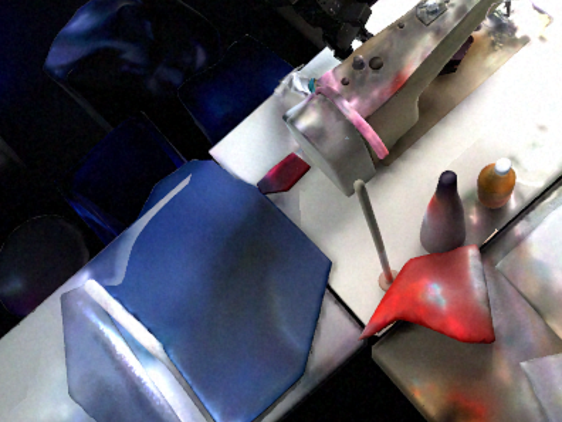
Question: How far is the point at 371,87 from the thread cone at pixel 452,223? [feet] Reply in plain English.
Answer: It comes to 1.1ft.

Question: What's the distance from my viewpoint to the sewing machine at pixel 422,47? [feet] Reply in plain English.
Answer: That's 4.9ft.

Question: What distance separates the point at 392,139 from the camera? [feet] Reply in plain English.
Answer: Roughly 5.4ft.

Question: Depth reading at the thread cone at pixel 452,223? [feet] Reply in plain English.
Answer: Depth: 4.8ft.

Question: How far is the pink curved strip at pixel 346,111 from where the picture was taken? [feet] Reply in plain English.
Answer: Maybe 4.8ft.

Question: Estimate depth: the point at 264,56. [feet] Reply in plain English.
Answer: The depth is 6.6ft.

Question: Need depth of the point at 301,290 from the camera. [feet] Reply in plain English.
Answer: Estimated at 5.3ft.

